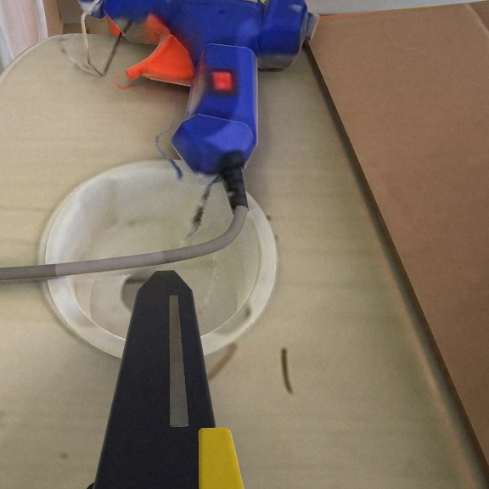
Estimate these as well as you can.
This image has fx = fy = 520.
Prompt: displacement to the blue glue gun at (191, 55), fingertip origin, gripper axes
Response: 0.9 cm to the right; 8.8 cm up; 14.9 cm forward

